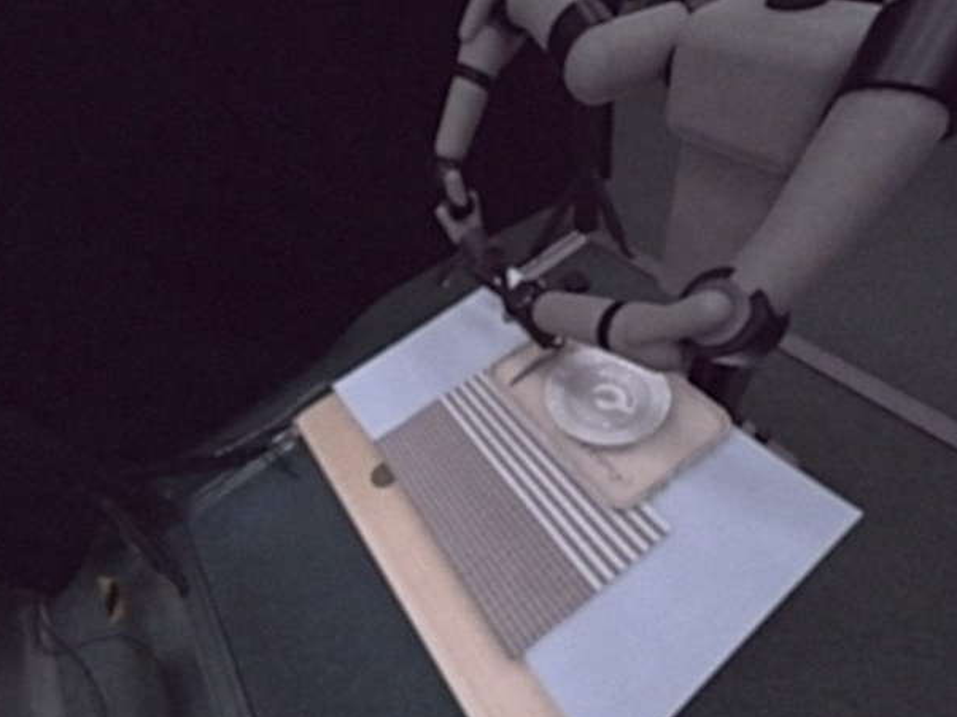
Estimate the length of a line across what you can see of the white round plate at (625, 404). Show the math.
Real size: about 20.6 cm
Edges: (548, 378), (661, 422)
Apparent size = sqrt((661 - 548)^2 + (422 - 378)^2) = 121 px
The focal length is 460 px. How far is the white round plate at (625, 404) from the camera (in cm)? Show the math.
Distance = focal length * real size / apparent size = 460 * 20.6 / 121 = 78.3 cm
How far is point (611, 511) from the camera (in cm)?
71.3
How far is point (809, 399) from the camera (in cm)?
148.4
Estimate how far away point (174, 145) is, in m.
1.264
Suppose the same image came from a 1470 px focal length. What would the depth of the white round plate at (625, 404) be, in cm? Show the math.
Distance = focal length * real size / apparent size = 1470 * 20.6 / 121 = 250.3 cm
